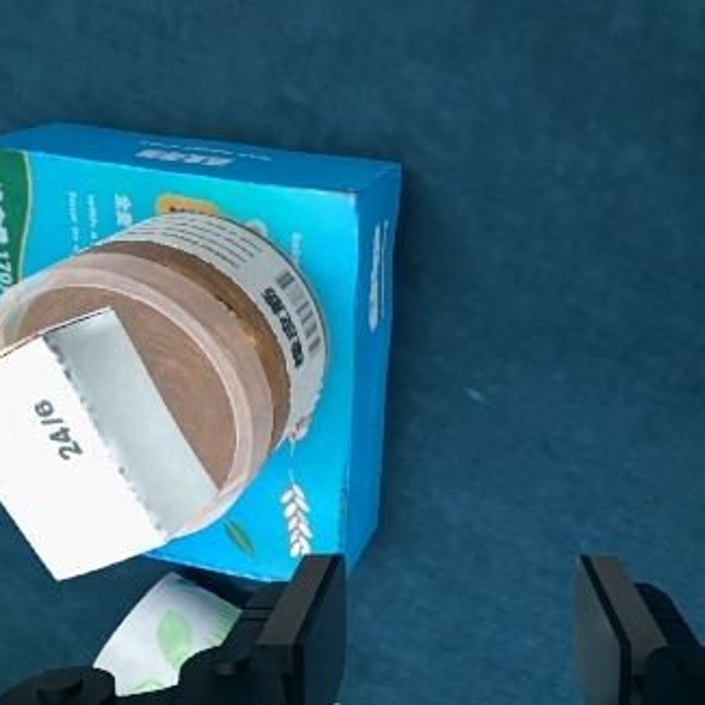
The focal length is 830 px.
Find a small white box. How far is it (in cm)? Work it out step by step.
Pixel: (133, 480)
Endpoints: (15, 343), (138, 554)
Size in the image = sqrt((138 - 15)^2 + (554 - 343)^2) = 244 px
Actual size ≈ 5.9 cm
Depth = focal length * actual size / size in the image = 830 * 5.9 / 244 = 20.1 cm
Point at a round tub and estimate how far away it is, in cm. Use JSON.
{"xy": [267, 298], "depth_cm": 24.0}
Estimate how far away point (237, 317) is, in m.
0.23
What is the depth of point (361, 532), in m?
0.34
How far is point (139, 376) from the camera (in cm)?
21.4
